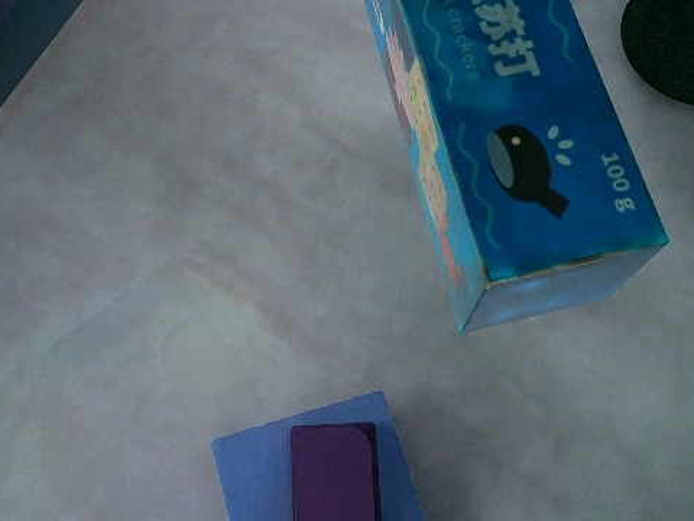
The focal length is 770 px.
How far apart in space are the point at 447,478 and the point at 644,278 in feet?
0.444

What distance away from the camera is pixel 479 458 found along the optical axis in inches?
13.78

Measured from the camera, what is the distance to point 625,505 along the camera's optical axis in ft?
1.124

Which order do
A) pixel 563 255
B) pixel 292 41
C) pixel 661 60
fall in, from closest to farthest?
pixel 563 255 → pixel 661 60 → pixel 292 41

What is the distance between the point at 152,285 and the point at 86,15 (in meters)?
0.169

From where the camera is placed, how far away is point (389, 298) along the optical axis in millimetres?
375

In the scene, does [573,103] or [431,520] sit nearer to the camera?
[573,103]

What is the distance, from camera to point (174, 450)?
0.353 metres

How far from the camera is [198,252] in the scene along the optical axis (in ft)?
1.260

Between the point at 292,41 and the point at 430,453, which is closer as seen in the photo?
the point at 430,453

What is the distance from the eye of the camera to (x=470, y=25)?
22.8 cm

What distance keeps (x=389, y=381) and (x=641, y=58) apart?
217 mm

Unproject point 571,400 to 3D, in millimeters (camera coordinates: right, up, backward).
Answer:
(103, -64, -358)

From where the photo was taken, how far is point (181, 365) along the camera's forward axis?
0.366 metres

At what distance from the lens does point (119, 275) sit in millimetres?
381

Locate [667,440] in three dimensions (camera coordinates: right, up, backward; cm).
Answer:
(14.4, -8.1, -35.1)
